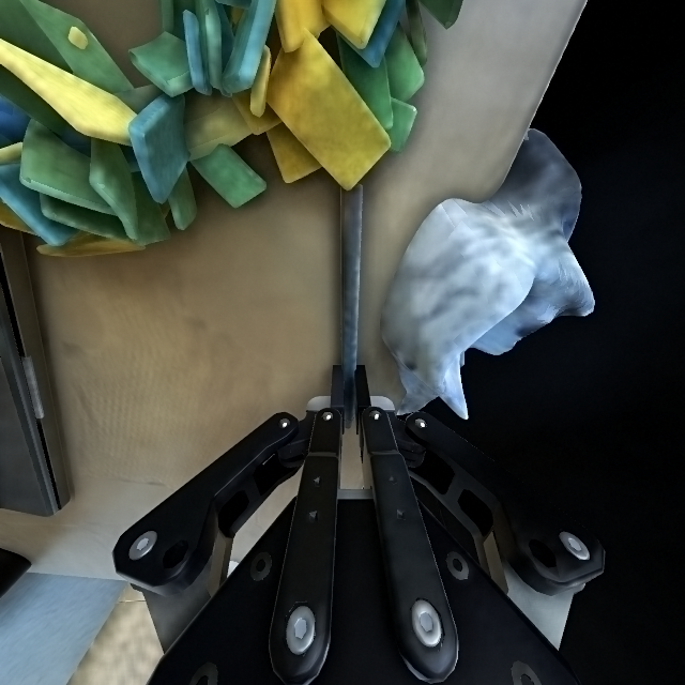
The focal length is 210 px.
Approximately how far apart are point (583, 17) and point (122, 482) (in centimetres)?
45.7

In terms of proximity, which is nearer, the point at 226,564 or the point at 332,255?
the point at 226,564

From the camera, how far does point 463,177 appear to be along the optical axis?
9.0cm

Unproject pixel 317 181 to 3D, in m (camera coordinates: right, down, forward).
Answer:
(-0.011, -0.070, 0.091)

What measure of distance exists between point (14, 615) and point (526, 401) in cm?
79.6

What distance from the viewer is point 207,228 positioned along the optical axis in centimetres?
10.0

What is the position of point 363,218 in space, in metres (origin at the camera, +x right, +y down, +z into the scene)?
(0.010, -0.058, 0.098)

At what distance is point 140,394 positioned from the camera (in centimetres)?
15.0

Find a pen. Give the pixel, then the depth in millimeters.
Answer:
[354, 210], 88 millimeters

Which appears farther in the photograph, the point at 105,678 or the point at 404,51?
the point at 105,678

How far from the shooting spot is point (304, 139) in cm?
6.8

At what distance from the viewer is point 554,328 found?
0.10 metres

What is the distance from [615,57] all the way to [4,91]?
0.704 ft

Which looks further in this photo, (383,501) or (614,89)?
(614,89)

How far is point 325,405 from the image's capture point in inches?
4.18

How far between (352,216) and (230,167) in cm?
4.9

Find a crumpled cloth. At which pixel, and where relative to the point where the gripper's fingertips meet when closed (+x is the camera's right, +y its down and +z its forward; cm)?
(434, 315), offset (3.4, -3.5, -5.2)

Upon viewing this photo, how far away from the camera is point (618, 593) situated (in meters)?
0.08

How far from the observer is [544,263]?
0.07 m
